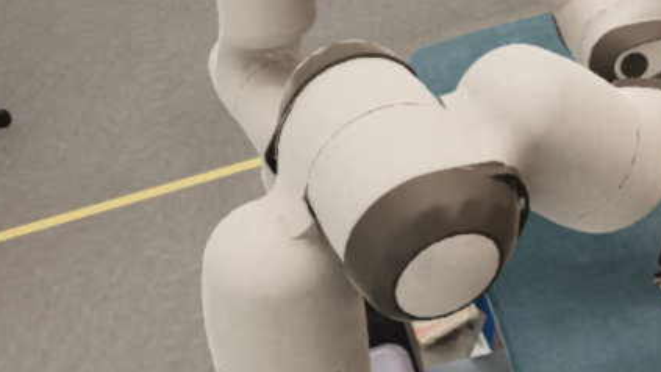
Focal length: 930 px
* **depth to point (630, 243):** 132.4 centimeters
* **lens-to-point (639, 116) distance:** 65.0 centimeters
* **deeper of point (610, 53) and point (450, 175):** point (610, 53)
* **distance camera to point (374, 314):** 140.0 centimeters
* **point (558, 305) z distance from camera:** 128.6 centimeters
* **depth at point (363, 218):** 55.2 centimeters
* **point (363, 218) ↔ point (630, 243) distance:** 87.9 centimeters
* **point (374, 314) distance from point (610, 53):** 57.3 centimeters
